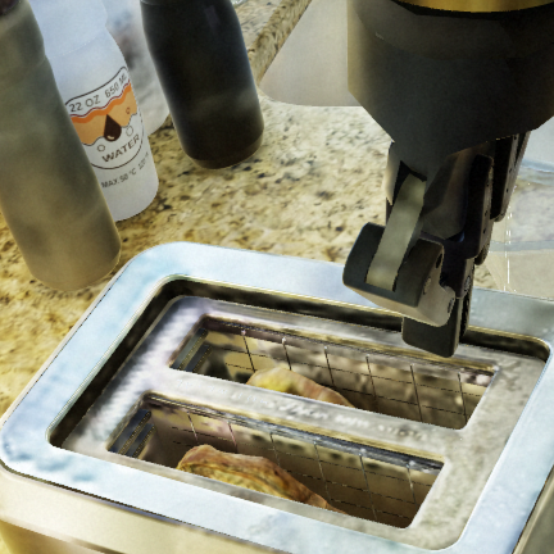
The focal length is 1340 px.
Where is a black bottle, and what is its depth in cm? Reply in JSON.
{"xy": [186, 0], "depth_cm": 97.8}
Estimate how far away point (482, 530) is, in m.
0.483
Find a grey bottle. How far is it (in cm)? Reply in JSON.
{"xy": [64, 249], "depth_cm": 97.0}
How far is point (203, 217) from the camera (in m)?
1.028
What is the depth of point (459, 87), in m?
0.393
